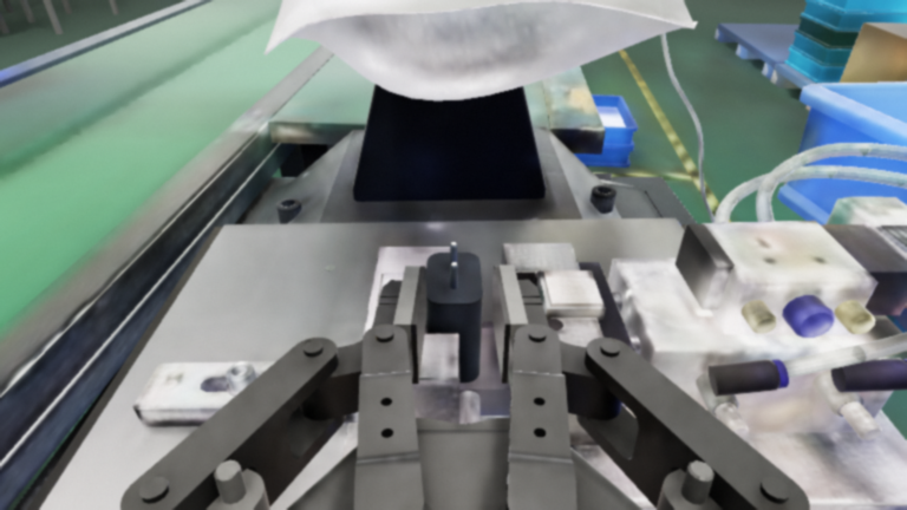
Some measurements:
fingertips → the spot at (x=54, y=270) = 38 centimeters
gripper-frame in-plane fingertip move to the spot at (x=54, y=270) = 31 centimeters left, 11 centimeters down
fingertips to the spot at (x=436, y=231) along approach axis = 21 centimeters
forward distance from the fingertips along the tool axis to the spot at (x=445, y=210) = 25 centimeters
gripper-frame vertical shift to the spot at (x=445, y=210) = 8 centimeters down
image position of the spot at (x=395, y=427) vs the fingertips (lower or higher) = lower
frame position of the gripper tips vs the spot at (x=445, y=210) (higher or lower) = lower
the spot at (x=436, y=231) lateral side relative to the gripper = left
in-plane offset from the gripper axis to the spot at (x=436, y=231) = 2 centimeters left, 8 centimeters down
